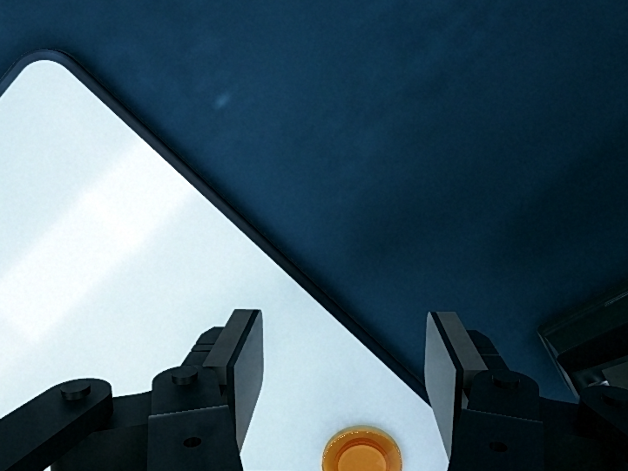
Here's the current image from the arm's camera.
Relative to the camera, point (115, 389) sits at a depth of 22.0 centimeters.
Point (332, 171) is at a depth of 20.3 centimeters.
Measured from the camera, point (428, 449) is 21.9 centimeters away.
